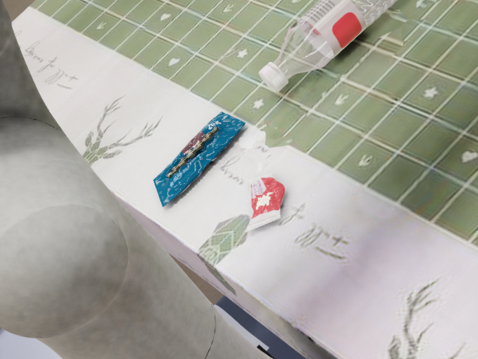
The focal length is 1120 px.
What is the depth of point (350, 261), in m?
1.048
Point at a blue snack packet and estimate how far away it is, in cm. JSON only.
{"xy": [187, 175], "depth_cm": 122.7}
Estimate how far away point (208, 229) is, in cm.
117.3
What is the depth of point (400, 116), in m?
1.146
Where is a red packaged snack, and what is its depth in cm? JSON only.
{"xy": [265, 207], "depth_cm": 113.3}
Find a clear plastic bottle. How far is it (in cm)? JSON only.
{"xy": [341, 20], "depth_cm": 122.6}
